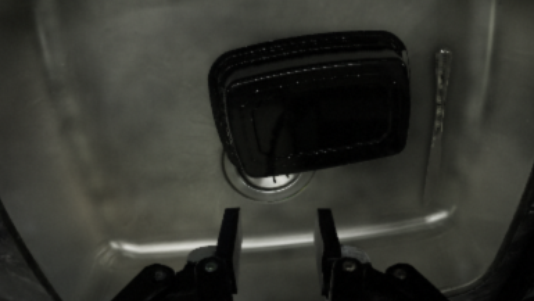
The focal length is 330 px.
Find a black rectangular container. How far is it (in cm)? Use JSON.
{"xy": [334, 101], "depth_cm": 30.8}
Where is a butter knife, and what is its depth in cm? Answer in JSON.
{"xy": [445, 63], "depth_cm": 32.9}
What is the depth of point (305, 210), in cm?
43.5
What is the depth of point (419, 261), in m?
0.406
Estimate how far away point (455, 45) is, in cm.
32.8
